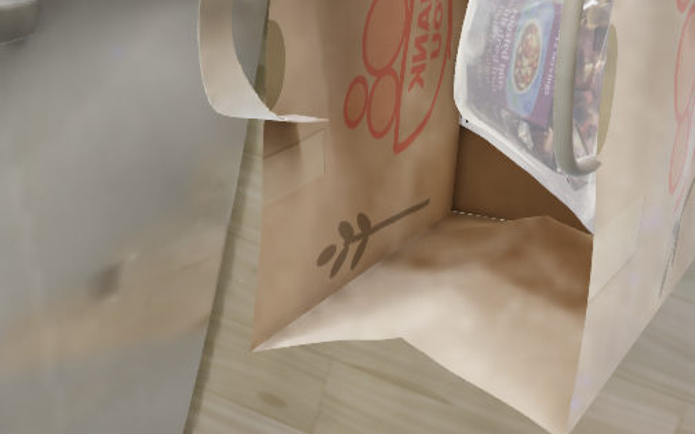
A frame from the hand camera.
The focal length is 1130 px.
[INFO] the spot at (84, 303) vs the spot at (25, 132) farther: the spot at (84, 303)
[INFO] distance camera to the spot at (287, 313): 53.8 cm
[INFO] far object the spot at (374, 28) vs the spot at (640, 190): the spot at (374, 28)
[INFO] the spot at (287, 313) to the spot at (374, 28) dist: 16.3 cm
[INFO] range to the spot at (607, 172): 42.3 cm
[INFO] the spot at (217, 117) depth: 148.4 cm
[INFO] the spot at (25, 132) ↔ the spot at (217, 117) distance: 38.4 cm
